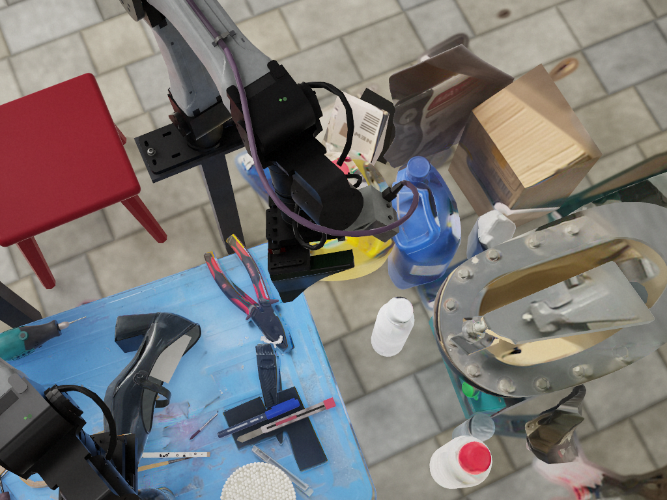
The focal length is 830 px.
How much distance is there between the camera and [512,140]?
161.7 centimetres

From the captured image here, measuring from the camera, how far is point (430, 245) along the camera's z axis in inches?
63.28

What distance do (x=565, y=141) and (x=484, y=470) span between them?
0.647 m

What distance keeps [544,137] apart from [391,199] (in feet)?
2.362

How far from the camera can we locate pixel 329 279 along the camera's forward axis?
5.852ft

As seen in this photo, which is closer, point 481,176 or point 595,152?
point 595,152

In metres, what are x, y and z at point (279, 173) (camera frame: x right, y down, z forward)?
(-0.060, -0.084, 0.919)

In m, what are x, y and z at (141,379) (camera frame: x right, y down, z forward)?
(-0.264, 0.177, 1.140)

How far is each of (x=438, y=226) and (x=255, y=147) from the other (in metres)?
0.783

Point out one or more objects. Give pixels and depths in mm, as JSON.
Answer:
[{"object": "long white strip", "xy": [193, 453], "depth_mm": 1188}, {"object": "clear blade case", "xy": [305, 485], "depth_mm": 1181}, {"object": "brown box", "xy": [525, 171], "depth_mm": 1597}]

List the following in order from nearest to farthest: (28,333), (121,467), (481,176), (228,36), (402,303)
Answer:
(228,36)
(121,467)
(28,333)
(402,303)
(481,176)

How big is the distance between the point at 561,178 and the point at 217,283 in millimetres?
760

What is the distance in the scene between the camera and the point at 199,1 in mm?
884

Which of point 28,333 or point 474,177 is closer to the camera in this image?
point 28,333

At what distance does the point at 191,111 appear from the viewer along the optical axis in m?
1.161

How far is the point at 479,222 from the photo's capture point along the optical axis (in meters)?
1.722

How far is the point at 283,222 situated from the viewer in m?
0.999

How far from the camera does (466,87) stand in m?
1.661
